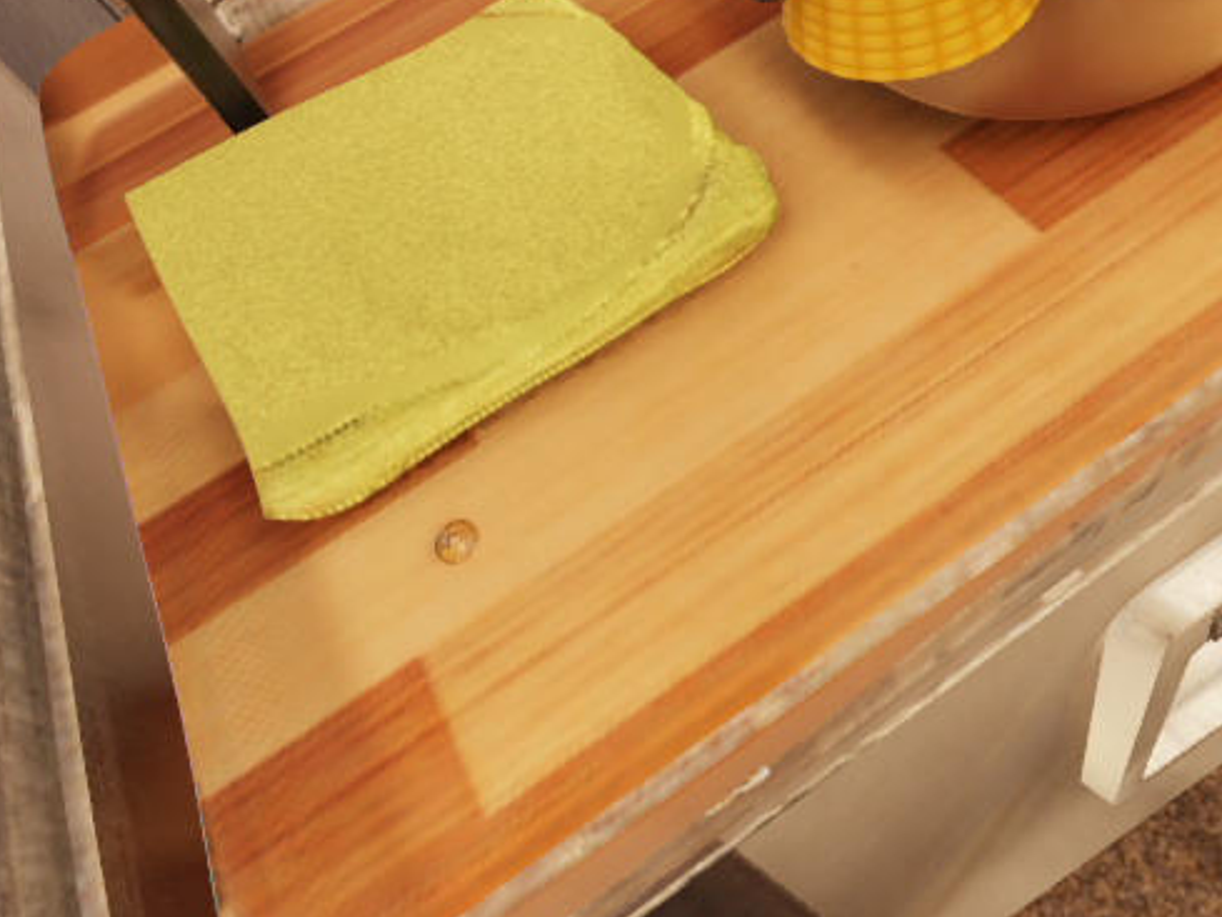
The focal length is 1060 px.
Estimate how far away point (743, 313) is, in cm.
20.1
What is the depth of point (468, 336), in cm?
20.0
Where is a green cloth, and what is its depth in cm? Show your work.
Location: (498, 203)
Edges: (205, 366), (704, 107)
Size in pixels = sqrt((704 - 205)^2 + (366 - 107)^2) = 562 px
Actual size ≈ 11.4 cm
Distance = focal length * actual size / size in pixels = 1060 * 11.4 / 562 = 21.5 cm
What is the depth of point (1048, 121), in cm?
21.1
